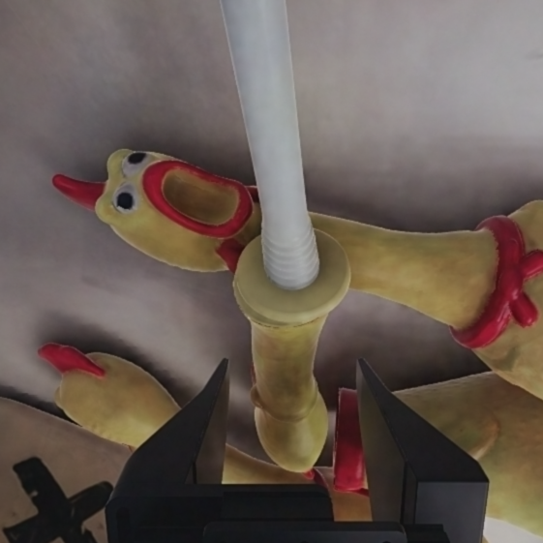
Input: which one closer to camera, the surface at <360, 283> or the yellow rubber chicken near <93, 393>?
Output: Closer: the surface at <360, 283>
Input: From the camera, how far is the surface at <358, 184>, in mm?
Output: Roughly 202 millimetres.
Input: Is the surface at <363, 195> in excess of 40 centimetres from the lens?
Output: No.
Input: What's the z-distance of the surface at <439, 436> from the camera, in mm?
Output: About 160 millimetres from the camera.
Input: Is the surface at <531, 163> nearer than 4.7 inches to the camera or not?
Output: No.
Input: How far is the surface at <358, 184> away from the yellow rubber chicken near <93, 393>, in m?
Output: roughly 0.151 metres
